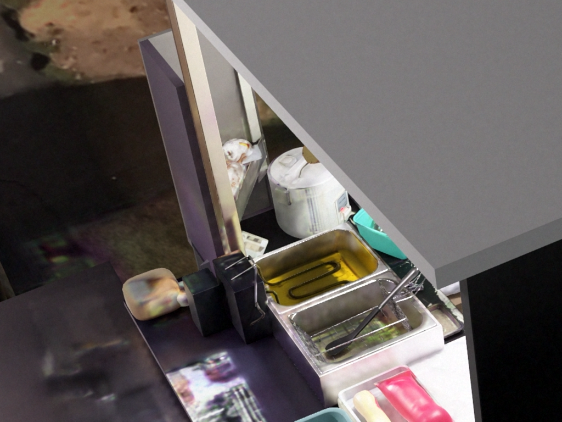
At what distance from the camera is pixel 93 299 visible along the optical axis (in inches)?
161.09

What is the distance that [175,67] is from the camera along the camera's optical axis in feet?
12.831

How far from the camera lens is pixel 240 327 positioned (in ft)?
12.287

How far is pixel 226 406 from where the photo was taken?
11.691 feet

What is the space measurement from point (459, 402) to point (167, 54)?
1.314m

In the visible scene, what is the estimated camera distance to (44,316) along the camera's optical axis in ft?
13.335

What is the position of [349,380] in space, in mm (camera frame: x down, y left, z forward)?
(439, -177, 3477)

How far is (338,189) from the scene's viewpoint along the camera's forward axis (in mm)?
4021

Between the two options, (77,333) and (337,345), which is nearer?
(337,345)

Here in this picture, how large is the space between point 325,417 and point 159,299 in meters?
0.917

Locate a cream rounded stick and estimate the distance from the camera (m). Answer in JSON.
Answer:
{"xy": [369, 405], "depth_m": 3.370}

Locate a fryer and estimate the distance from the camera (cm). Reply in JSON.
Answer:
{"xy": [253, 308], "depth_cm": 369.6}

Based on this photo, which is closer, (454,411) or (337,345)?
(454,411)

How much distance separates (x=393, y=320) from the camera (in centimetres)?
368.3

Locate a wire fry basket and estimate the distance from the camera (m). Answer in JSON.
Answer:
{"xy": [317, 356], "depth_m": 3.511}

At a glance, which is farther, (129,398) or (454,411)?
(129,398)

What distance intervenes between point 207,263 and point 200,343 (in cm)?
32.8

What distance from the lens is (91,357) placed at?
3.867 meters

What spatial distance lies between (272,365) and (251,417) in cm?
20.1

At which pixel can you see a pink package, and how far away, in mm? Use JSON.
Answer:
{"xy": [421, 404], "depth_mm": 3302}

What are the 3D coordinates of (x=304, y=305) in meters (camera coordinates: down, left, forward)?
(0.258, -0.064, 3.670)
